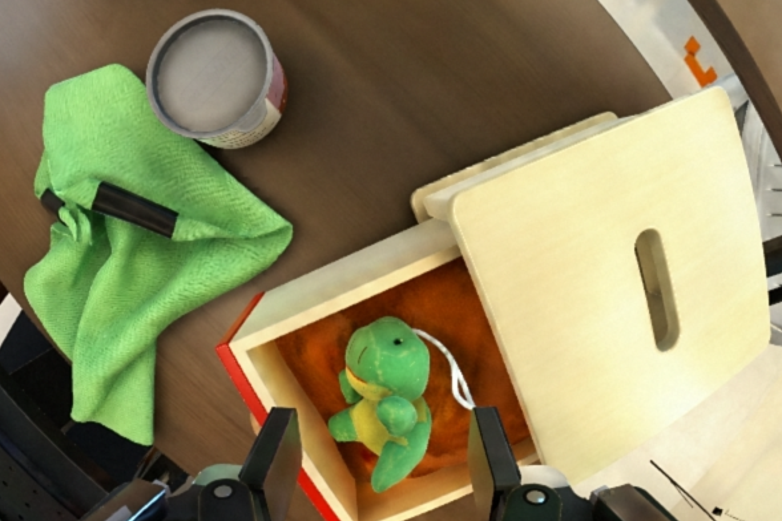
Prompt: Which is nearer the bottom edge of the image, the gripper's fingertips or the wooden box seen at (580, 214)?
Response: the gripper's fingertips

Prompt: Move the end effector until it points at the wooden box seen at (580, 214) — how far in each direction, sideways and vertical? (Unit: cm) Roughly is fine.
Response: right 7 and up 6

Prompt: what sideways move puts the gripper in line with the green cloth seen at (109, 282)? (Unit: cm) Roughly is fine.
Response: left 17

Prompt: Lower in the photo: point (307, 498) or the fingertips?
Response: point (307, 498)

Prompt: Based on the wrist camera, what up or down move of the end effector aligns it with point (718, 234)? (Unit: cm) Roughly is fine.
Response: up 5

